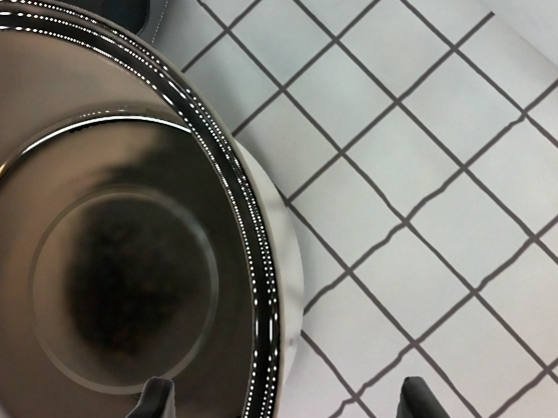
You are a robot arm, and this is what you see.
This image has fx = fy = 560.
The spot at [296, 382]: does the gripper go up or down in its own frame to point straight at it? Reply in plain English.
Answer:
It's down in the gripper's frame.
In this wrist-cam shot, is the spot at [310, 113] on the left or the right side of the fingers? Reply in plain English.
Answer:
That's right.
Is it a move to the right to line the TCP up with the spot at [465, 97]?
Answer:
Yes
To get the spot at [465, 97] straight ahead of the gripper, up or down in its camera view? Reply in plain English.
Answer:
Direction: up.
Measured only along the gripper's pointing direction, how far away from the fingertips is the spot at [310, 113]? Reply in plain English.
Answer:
Still 19 cm.
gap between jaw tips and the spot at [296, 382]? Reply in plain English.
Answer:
16 cm from the fingertips.
